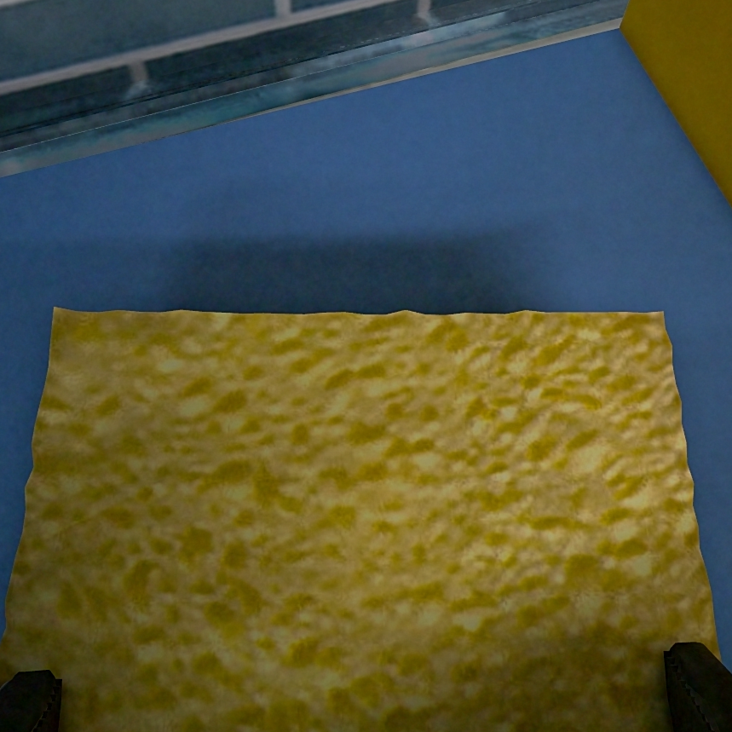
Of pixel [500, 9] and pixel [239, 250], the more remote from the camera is pixel [500, 9].
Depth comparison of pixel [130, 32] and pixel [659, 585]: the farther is pixel [130, 32].
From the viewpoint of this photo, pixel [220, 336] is 11.0 cm away.
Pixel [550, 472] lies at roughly 10.4 cm from the camera.
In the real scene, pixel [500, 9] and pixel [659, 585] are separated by 34.4 cm, point to point.
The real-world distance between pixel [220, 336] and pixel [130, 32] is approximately 27.6 cm.
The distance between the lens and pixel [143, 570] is 9.8 cm.
